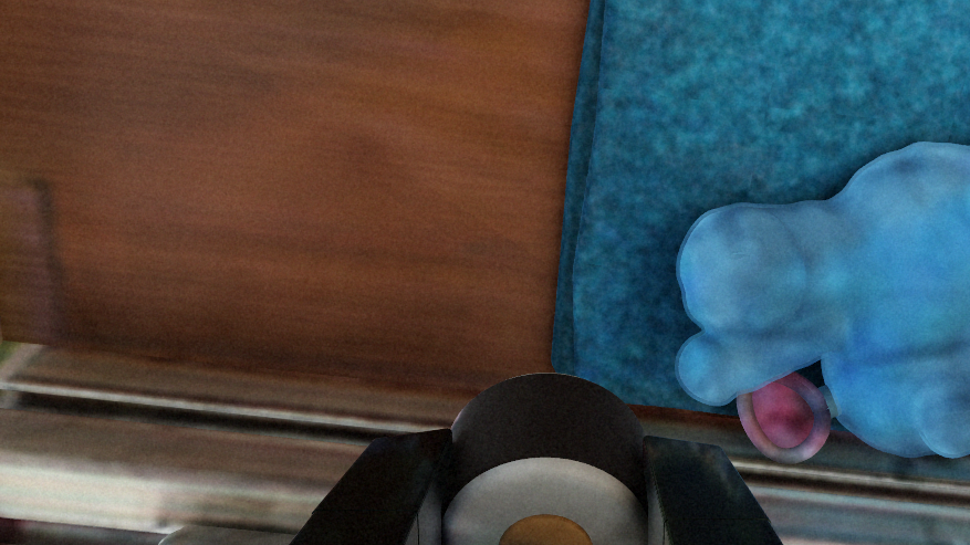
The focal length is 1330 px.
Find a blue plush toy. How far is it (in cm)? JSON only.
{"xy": [946, 273], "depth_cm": 23.1}
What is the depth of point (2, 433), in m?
0.25
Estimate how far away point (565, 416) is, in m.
0.20
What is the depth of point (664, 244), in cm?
25.7
